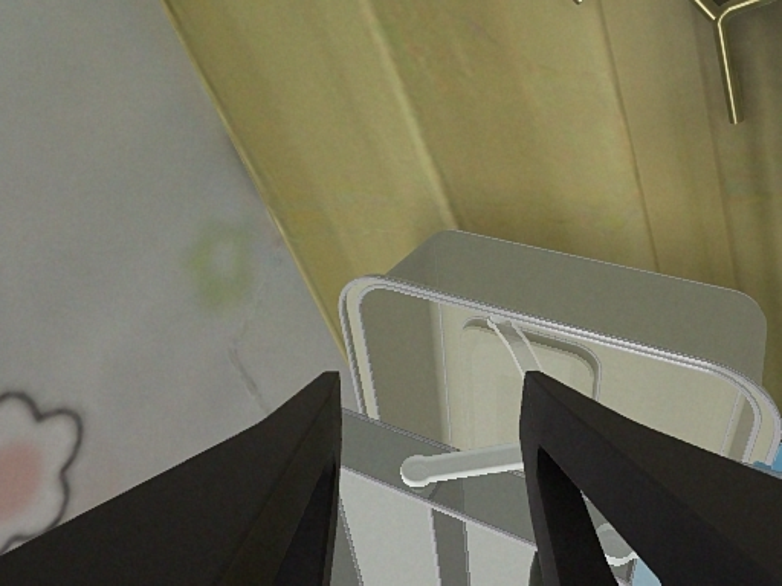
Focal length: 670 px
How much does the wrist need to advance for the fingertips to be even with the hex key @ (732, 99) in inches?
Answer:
approximately 4.4 inches
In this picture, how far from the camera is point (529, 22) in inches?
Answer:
approximately 9.2 inches
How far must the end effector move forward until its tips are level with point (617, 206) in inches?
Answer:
approximately 5.6 inches
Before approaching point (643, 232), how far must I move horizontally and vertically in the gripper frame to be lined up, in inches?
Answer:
3.5 inches to the right, 0.8 inches down
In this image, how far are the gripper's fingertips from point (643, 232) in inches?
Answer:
approximately 6.5 inches
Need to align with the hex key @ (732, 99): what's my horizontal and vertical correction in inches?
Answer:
3.9 inches to the right, 1.3 inches up
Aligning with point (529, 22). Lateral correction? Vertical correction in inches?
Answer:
1.6 inches to the right, 2.1 inches up
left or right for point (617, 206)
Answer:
right
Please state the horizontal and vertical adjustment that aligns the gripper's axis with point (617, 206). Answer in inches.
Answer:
3.1 inches to the right, 0.5 inches down
